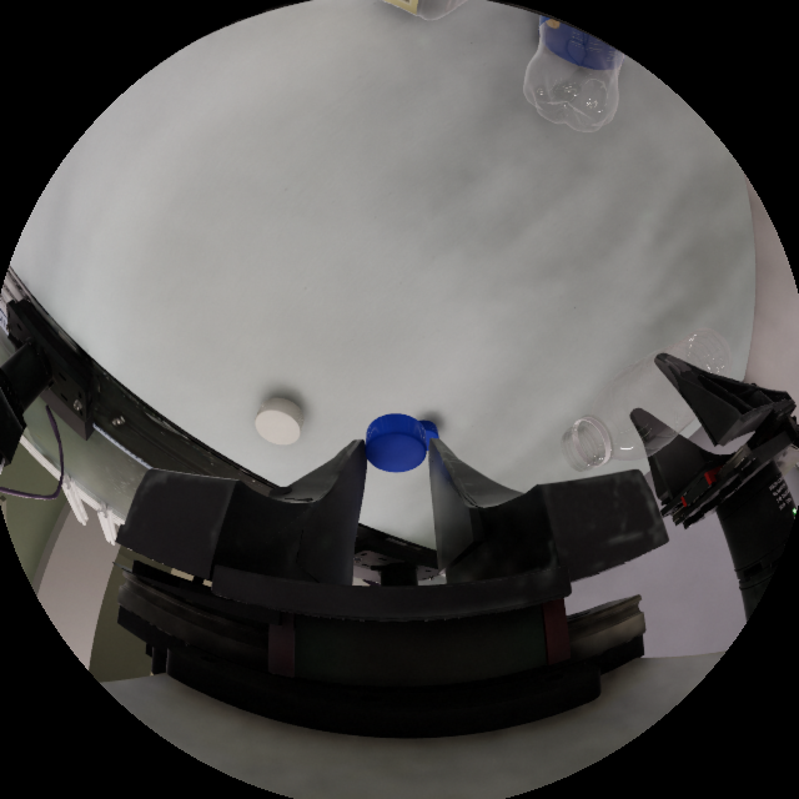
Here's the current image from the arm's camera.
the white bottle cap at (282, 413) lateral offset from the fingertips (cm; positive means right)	-9
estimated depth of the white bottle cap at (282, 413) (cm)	22
